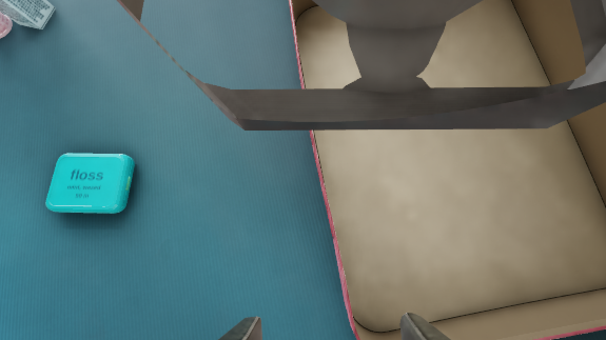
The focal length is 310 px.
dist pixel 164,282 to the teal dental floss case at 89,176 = 91 mm
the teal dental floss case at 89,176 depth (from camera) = 227 mm
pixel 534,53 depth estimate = 227 mm
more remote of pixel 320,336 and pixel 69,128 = pixel 69,128
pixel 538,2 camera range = 215 mm
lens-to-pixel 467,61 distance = 231 mm
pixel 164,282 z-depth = 217 mm
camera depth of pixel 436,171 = 214 mm
